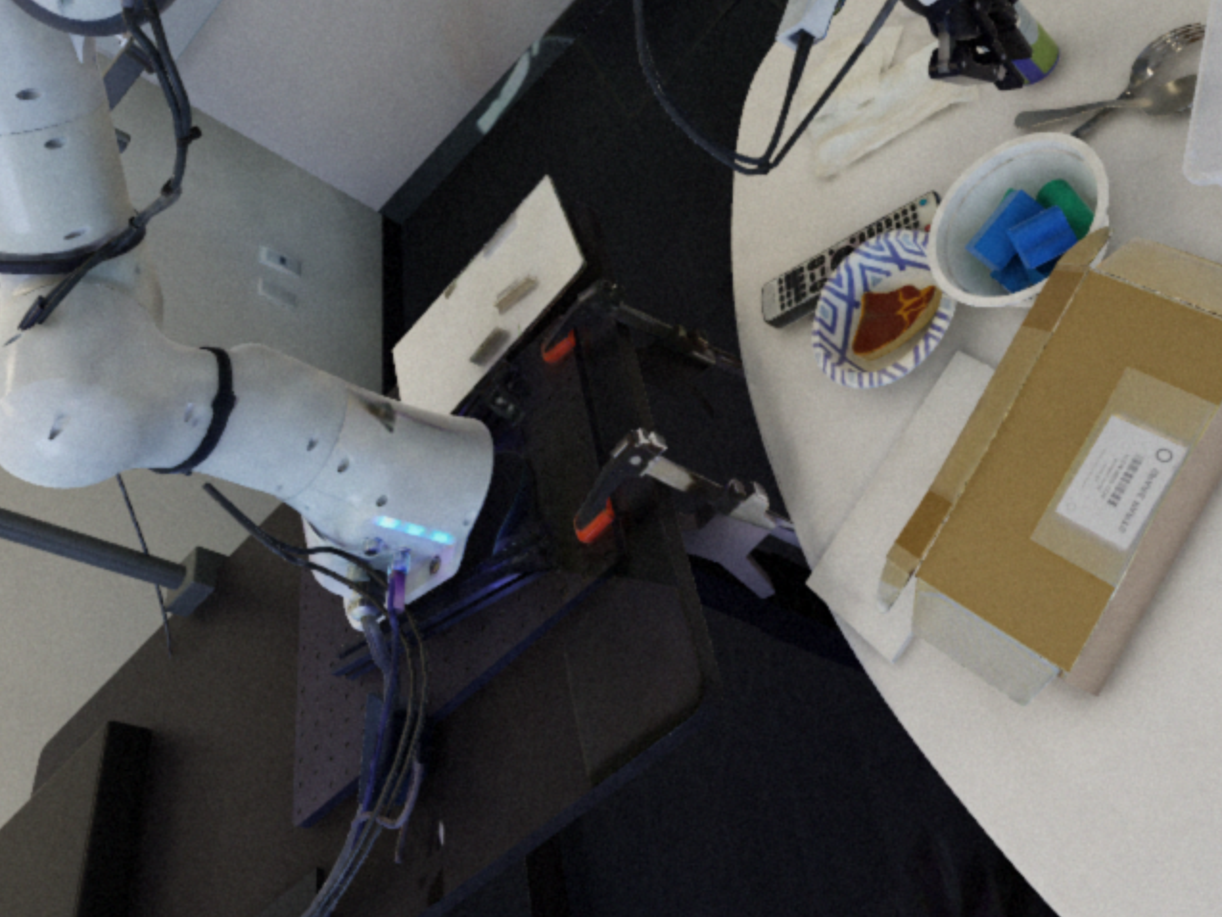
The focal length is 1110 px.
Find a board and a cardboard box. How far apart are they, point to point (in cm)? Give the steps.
Board: at (463, 315), depth ≈ 122.0 cm
Cardboard box: at (1061, 522), depth ≈ 72.6 cm
Gap in the image plane ≈ 50.9 cm
Depth gap = 122.0 − 72.6 = 49.4 cm
Straight-line distance = √(gap in the image plane² + depth gap²) = √(50.9² + 49.4²) = 70.9 cm
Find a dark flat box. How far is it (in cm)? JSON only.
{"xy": [68, 862], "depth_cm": 123.7}
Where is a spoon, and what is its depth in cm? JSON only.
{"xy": [1184, 87], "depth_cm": 87.8}
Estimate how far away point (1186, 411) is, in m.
0.710
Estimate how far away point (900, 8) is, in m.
1.162
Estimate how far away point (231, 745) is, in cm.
121.2
